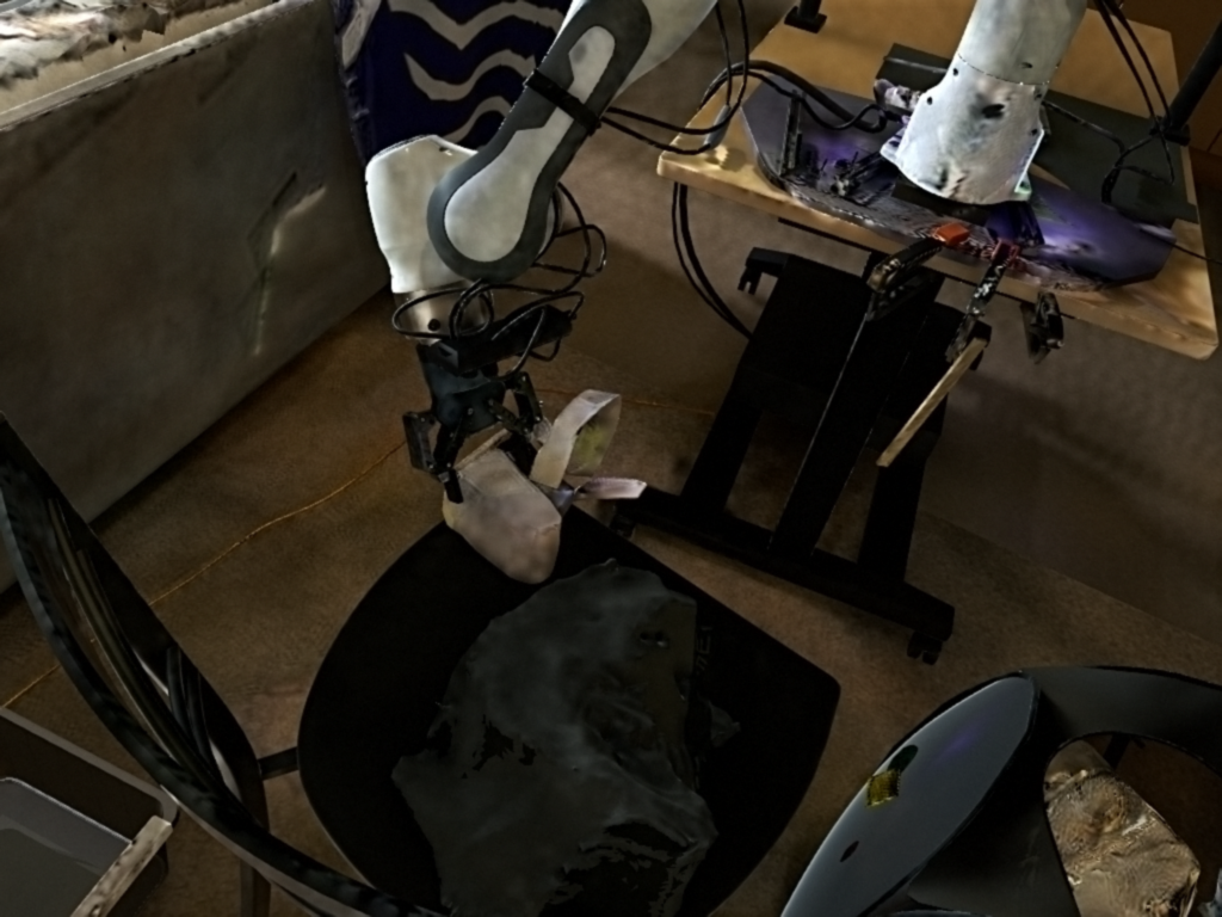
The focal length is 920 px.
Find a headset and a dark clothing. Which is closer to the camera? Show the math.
Headset: at (514, 529), depth ≈ 93.5 cm
Dark clothing: at (586, 659), depth ≈ 81.8 cm
Depths: 81.8 < 93.5
Answer: dark clothing
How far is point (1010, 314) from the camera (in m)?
2.43
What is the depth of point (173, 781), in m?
0.38
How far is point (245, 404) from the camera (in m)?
1.77
